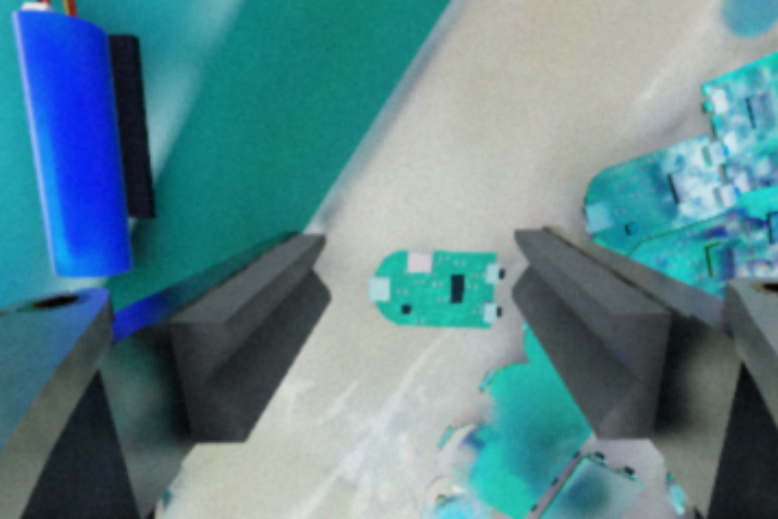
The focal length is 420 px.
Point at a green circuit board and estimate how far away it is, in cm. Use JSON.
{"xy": [402, 278], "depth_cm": 12.9}
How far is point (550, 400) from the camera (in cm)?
13.2
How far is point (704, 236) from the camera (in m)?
0.12
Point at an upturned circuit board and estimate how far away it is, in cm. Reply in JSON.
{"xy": [589, 509], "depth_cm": 14.3}
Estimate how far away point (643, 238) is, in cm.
11.9
